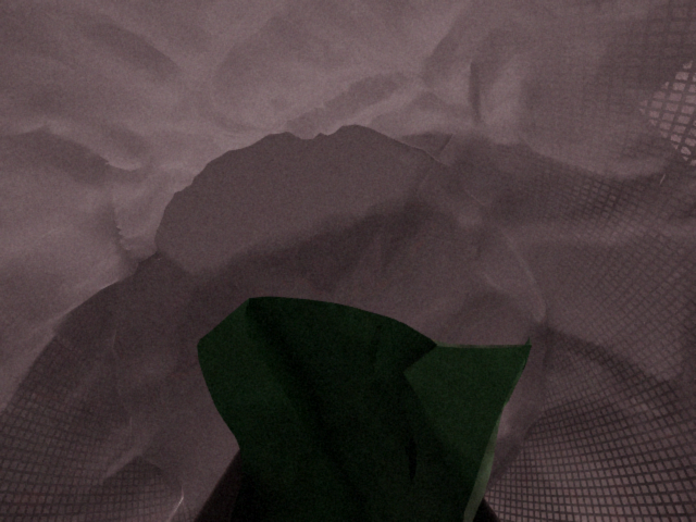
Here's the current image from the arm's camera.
depth to the green paper scrap at (355, 392) ... 7.4 cm
camera range to the spot at pixel (361, 364) ... 6.9 cm
the spot at pixel (375, 401) to the spot at pixel (425, 470) straight line ... 1.2 cm
camera-to-spot at pixel (328, 378) distance ... 7.8 cm
